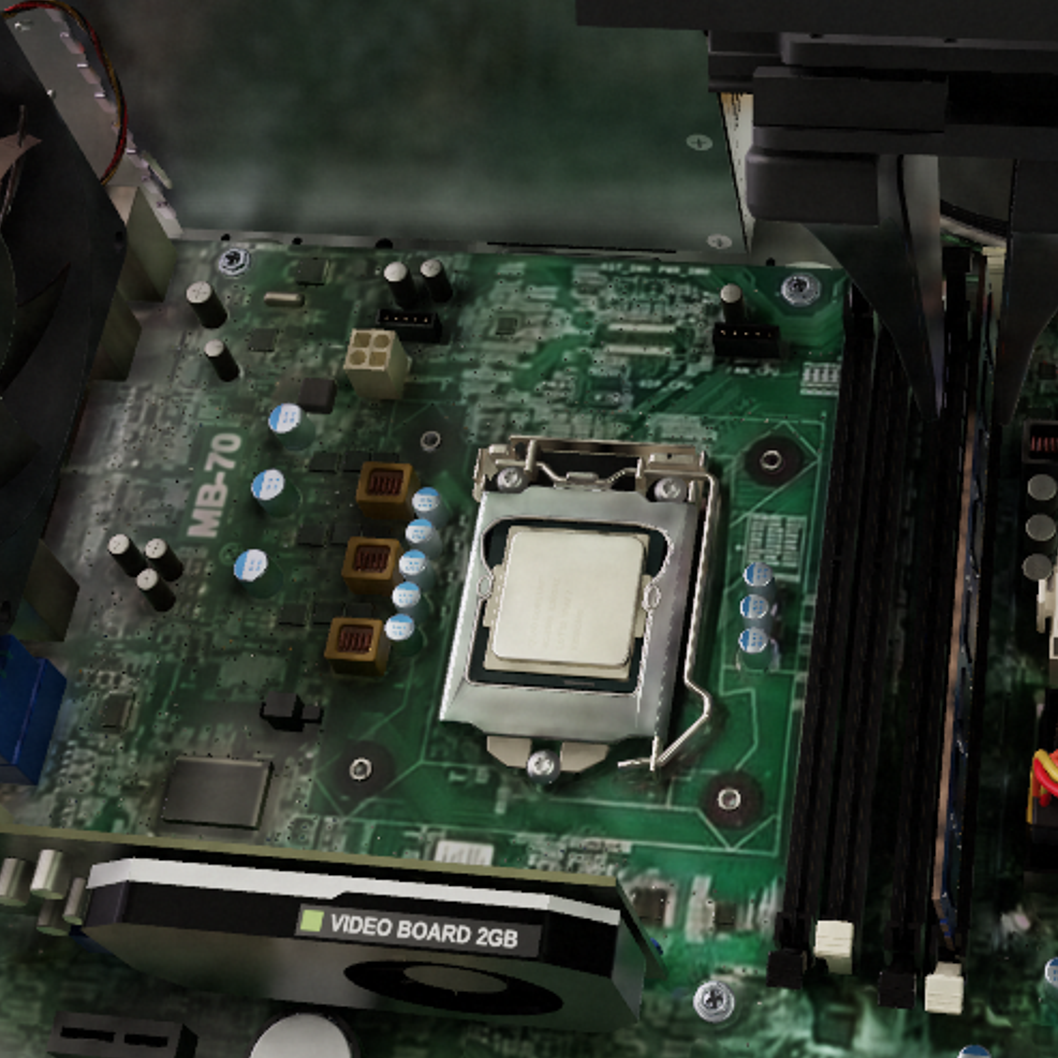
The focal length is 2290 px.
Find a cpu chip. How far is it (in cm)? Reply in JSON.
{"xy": [552, 627], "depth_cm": 46.5}
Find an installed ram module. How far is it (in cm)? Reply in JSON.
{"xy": [979, 453], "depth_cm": 45.2}
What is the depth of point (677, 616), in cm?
46.5
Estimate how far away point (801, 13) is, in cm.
29.0
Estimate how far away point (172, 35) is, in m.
0.48
